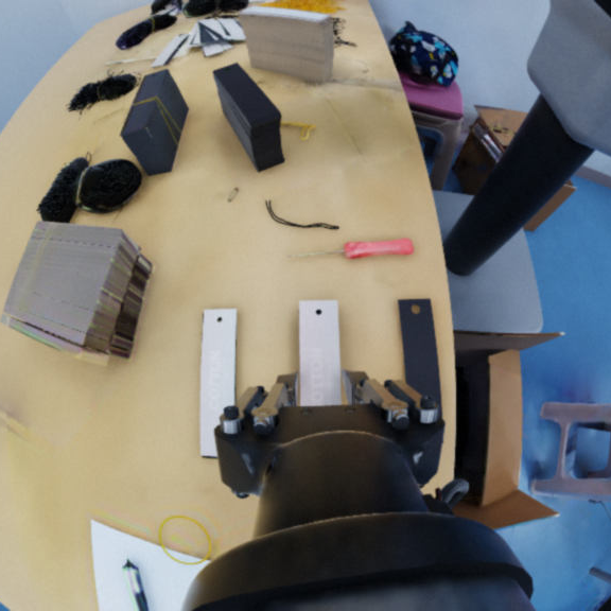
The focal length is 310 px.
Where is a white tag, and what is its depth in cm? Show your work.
Location: (316, 370)
Edge pixels: (300, 353), (339, 352)
Size in the image = √((339 - 300)² + (353 - 352)²) = 39 px
Real size ≈ 2.9 cm
Distance from the camera = focal length · real size / size in the image = 310 · 2.9 / 39 = 23.1 cm
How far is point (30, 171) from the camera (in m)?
0.361
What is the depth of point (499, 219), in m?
0.531
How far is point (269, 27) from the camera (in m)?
0.297
